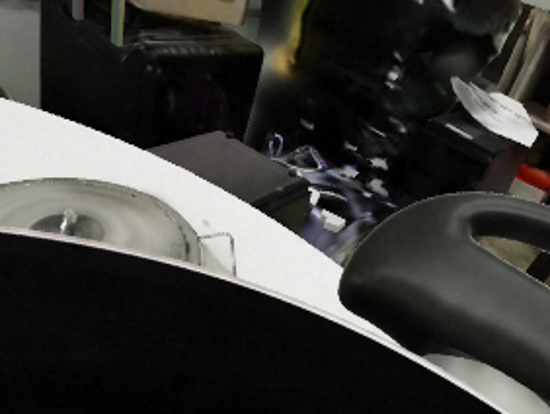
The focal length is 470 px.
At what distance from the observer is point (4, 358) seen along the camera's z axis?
0.095 m

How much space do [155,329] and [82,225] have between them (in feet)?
0.337

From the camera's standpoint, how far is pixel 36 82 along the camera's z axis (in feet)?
4.050

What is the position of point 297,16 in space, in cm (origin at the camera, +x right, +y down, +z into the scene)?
(7.9, -55.5, 135.7)

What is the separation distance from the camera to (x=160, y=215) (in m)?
0.199

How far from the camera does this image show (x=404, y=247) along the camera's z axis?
0.105 m

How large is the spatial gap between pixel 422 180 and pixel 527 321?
4.215 feet

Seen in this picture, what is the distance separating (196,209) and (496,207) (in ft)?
0.496

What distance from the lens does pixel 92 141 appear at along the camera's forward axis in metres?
0.327

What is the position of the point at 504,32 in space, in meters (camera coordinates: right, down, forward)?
(0.714, -0.540, 1.348)

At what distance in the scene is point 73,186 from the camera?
202mm

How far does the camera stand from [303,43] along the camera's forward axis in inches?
54.09

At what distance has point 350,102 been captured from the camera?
130.0 cm

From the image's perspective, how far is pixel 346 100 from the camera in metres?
1.309

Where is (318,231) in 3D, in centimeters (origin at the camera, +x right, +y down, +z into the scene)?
(11.9, 5.7, 114.7)

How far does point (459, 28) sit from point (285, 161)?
579 millimetres
